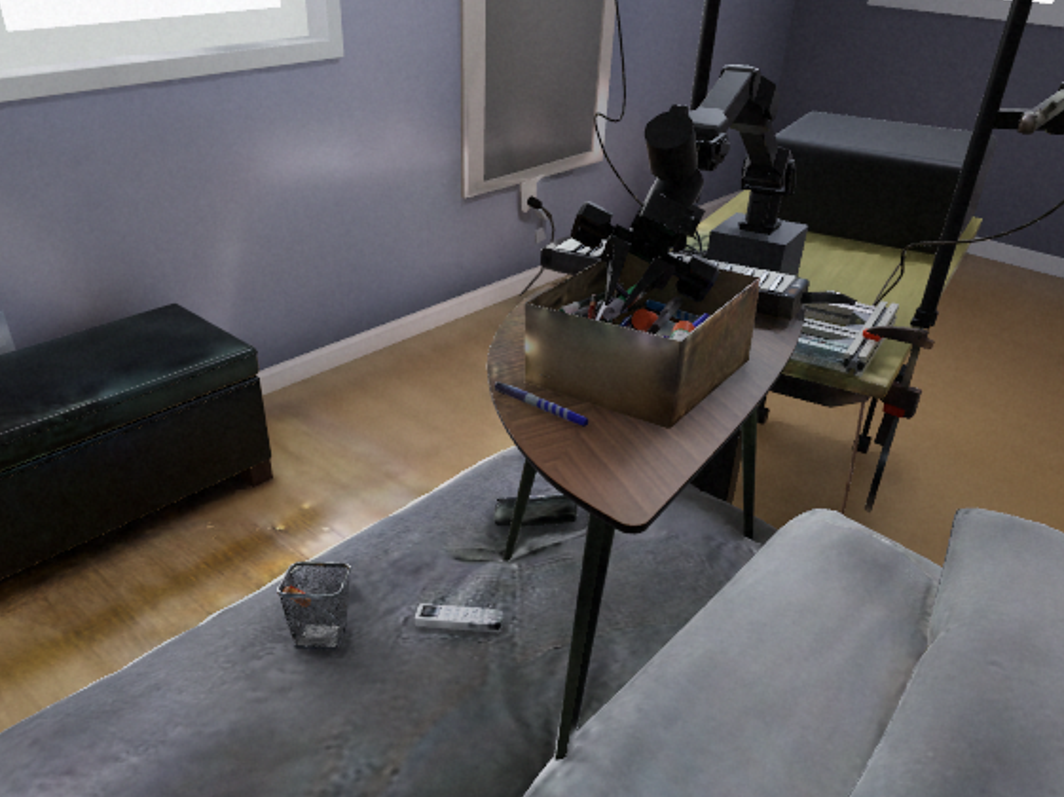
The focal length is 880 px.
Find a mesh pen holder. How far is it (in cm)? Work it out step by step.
Position in the image: (329, 632)
Opposite edges: (309, 648), (315, 561)
Size in pixels = sqrt((315 - 309)**2 + (648 - 561)**2) = 87 px
Real size ~ 13.8 cm
Depth = focal length * real size / size in pixels = 880 * 13.8 / 87 = 139.6 cm
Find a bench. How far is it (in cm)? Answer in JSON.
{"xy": [74, 460], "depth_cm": 209.9}
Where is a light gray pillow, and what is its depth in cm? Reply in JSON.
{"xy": [1047, 701], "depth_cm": 95.8}
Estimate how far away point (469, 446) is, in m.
2.766
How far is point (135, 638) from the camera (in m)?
2.044
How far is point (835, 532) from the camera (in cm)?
136.1
